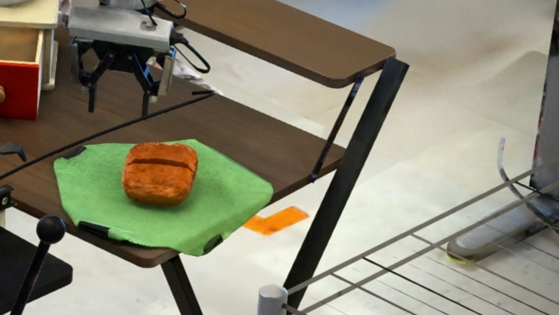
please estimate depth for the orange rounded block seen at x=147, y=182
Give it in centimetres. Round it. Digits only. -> 438
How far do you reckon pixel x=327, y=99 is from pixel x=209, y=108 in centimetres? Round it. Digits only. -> 169
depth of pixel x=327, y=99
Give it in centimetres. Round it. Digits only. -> 637
